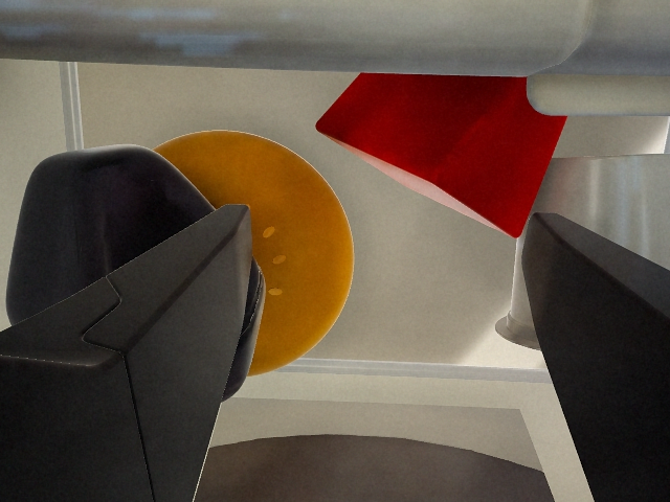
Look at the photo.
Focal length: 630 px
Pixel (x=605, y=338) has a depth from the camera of 0.081 m.
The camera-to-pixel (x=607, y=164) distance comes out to 0.141 m.
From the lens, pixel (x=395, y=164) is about 0.131 m away.
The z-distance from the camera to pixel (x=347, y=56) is 0.046 m.
